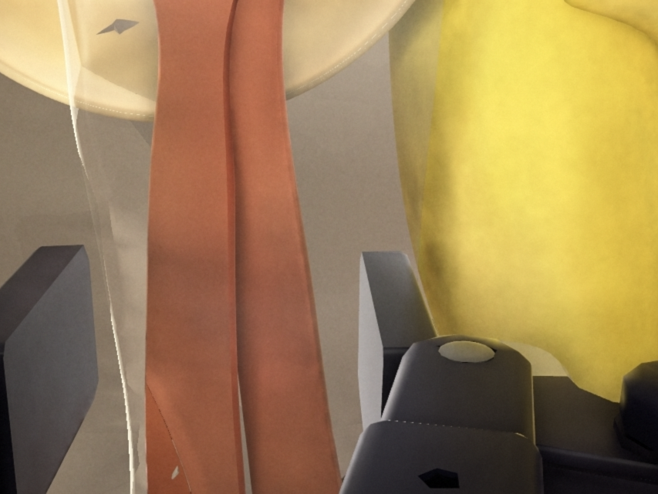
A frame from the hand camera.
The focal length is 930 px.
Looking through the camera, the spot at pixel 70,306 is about 0.115 meters away.
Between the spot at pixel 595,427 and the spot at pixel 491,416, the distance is 0.015 meters.
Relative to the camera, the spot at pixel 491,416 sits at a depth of 0.070 meters.
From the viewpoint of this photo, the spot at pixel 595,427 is 0.081 meters away.
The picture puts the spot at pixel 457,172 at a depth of 0.127 meters.
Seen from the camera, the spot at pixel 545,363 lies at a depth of 0.094 meters.
